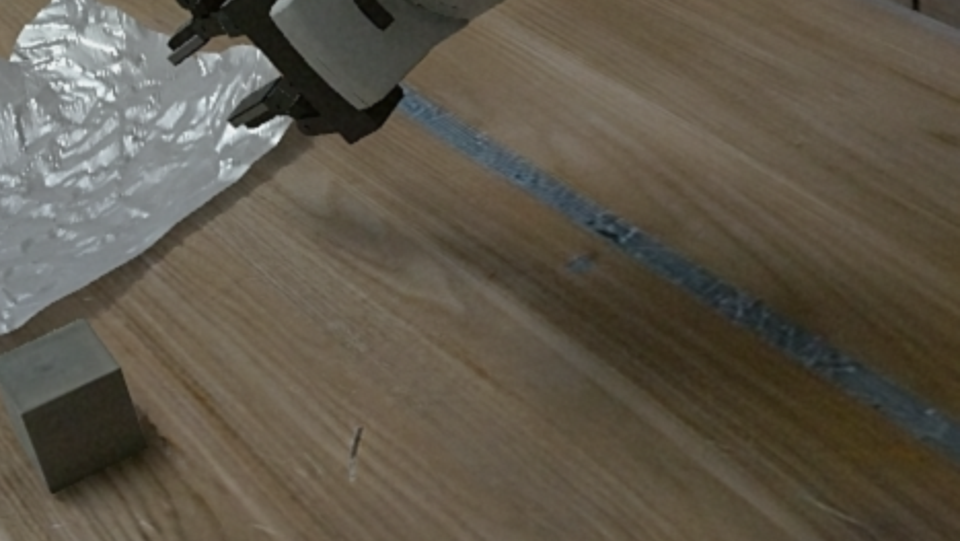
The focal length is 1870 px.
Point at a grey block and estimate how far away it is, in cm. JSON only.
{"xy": [70, 369], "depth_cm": 91.2}
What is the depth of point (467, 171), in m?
1.082
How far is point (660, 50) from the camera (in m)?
1.150
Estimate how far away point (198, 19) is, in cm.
99.0
